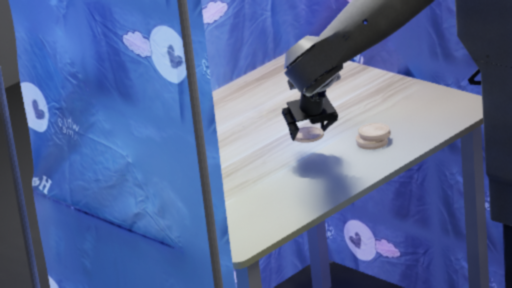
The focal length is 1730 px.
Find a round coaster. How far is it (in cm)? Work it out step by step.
Position in the image: (376, 132)
Opposite edges: (358, 131), (389, 131)
Size in the image = 389 - 358 = 31 px
True size ~ 8.0 cm
Depth = focal length * true size / size in the image = 1730 * 8.0 / 31 = 446.5 cm
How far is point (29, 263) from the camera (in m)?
4.449
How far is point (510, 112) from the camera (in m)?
3.915
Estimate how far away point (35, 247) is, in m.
5.600
